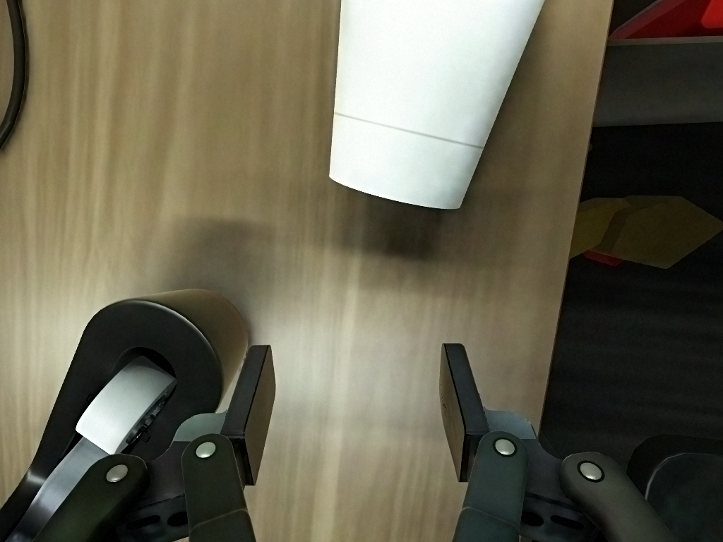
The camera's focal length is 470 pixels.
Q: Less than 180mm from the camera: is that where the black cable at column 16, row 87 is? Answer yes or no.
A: No
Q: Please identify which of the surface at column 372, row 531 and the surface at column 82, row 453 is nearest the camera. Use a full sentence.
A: Between the surface at column 372, row 531 and the surface at column 82, row 453, the one more in the foreground is the surface at column 82, row 453.
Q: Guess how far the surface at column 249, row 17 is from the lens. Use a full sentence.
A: Looking through the camera, the surface at column 249, row 17 is about 231mm away.
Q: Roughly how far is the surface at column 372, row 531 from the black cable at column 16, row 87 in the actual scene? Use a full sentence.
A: Measured in 3D, the distance from the surface at column 372, row 531 to the black cable at column 16, row 87 is 305mm.
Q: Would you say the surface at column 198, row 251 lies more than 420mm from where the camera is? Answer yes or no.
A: No
